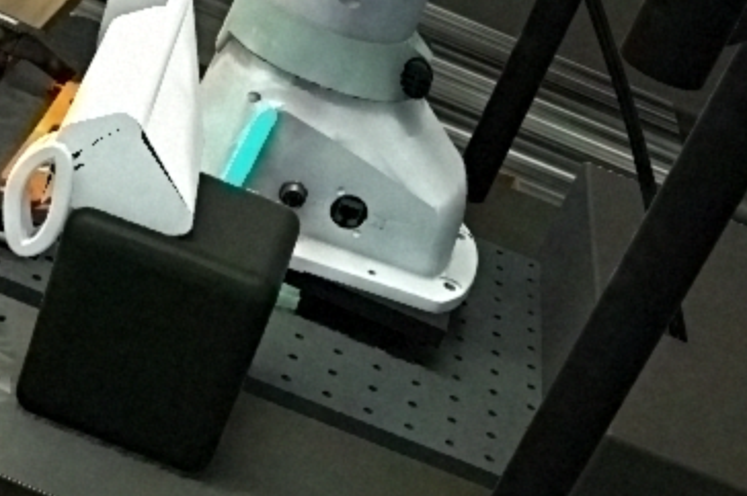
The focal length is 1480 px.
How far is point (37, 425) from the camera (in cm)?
76.5
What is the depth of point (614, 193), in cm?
107.4
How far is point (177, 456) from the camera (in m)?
0.763
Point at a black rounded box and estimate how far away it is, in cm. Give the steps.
Location: (195, 320)
Endpoints: (43, 136), (297, 238)
Size in the image = sqrt((297 - 43)^2 + (238 - 136)^2) = 274 px
Real size ≈ 14.4 cm
Depth = focal length * real size / size in the image = 1480 * 14.4 / 274 = 77.8 cm
